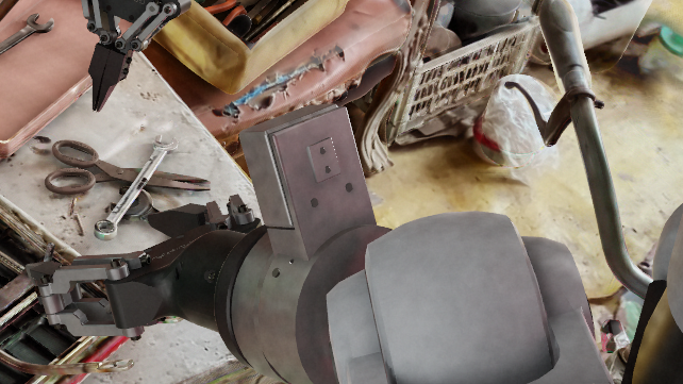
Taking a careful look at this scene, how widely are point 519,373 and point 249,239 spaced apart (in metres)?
0.158

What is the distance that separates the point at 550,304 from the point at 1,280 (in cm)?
53.9

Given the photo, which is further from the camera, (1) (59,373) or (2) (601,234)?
(2) (601,234)

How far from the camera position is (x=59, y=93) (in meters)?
1.083

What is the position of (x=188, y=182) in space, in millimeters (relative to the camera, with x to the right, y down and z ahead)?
(-132, -8, 1039)

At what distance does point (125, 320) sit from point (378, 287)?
0.194 meters

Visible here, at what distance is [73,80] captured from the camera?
43.27 inches

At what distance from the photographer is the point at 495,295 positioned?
42.1 centimetres

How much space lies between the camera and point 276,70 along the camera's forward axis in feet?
5.459

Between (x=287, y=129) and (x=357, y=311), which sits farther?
(x=287, y=129)

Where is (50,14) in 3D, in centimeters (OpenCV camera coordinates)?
(-28.1, -17.1, 116.0)

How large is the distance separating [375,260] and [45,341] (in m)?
0.465

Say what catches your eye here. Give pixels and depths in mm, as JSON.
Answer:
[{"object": "silver combination wrench", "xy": [128, 199], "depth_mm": 995}, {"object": "grey open end wrench", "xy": [32, 26], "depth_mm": 1132}]

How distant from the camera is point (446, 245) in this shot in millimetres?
434

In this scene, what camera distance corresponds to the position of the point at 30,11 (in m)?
1.157

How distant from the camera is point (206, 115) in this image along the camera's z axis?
1601 mm

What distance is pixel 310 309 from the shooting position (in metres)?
0.484

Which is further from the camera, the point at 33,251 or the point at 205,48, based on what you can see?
the point at 205,48
